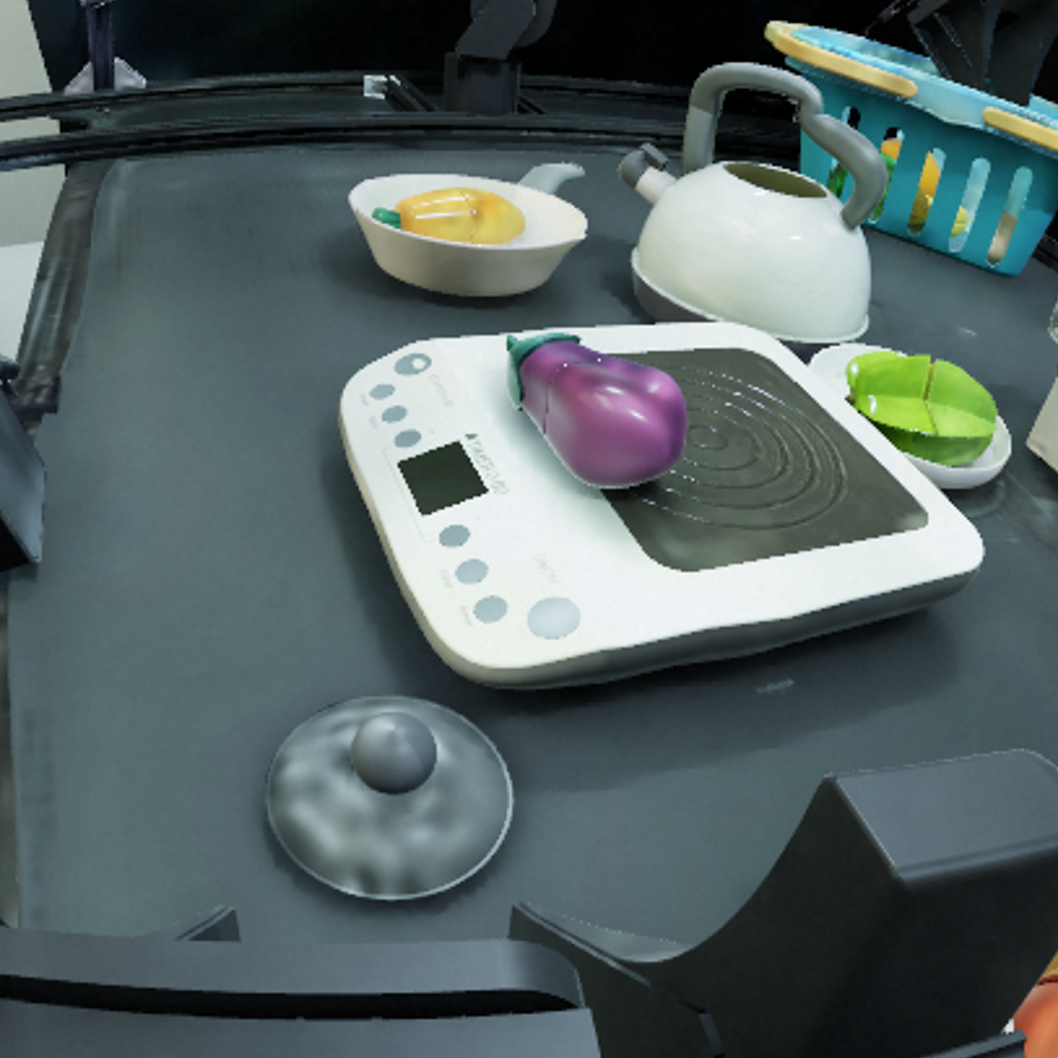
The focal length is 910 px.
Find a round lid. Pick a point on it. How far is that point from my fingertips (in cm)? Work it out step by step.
Where the fingertips would meet: pixel (374, 926), depth: about 15.3 cm
Round lid: pixel (430, 791), depth: about 19.9 cm
Forward = object depth - fingertip depth = 19.9 - 15.3 = 4.6 cm
Right of the fingertips: about 1.1 cm
Down from the fingertips: about -1.3 cm
Total distance = sqrt(forward^2 + right^2 + down^2) = sqrt(4.6^2 + 1.1^2 + (-1.3)^2) = 4.9 cm
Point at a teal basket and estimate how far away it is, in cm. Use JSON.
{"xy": [999, 152], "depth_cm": 47.8}
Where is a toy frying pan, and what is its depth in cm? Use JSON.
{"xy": [516, 266], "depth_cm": 39.5}
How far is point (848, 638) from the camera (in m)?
0.261
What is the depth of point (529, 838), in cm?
20.6
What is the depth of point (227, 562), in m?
0.274
